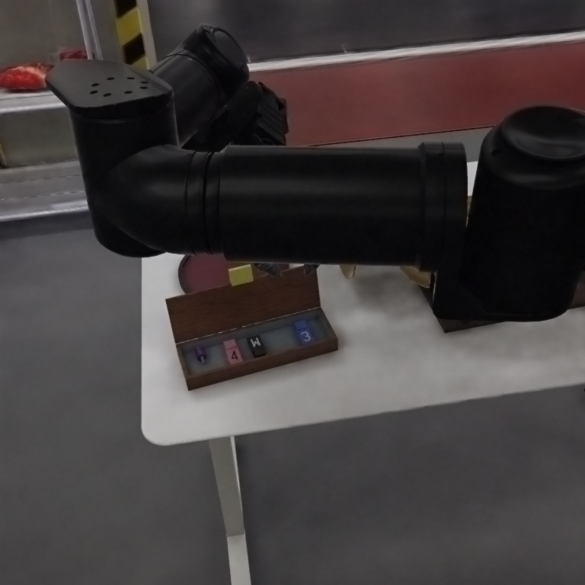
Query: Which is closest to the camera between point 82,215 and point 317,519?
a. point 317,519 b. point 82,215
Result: a. point 317,519
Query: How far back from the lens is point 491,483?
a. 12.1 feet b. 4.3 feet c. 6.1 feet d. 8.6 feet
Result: c. 6.1 feet
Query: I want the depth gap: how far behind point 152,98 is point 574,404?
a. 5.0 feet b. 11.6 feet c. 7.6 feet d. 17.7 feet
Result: a. 5.0 feet
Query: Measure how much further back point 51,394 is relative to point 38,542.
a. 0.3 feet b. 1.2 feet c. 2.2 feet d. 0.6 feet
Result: b. 1.2 feet
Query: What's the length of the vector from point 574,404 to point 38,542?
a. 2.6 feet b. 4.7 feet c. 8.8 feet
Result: b. 4.7 feet
